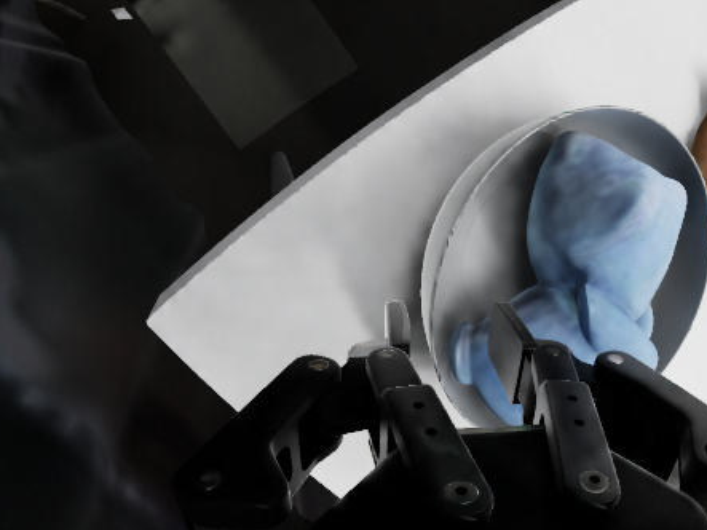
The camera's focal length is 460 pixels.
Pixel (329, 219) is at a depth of 22 cm.
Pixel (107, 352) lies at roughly 46 cm from the camera.
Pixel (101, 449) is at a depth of 35 cm.
